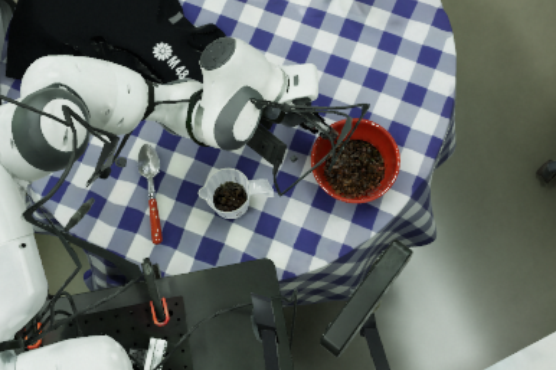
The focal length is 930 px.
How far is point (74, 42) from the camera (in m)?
1.868
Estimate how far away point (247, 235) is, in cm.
174.8
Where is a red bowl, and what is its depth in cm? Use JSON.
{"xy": [365, 127], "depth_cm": 176.5}
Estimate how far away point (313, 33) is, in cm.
190.2
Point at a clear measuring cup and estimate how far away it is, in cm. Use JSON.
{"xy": [218, 176], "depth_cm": 172.5}
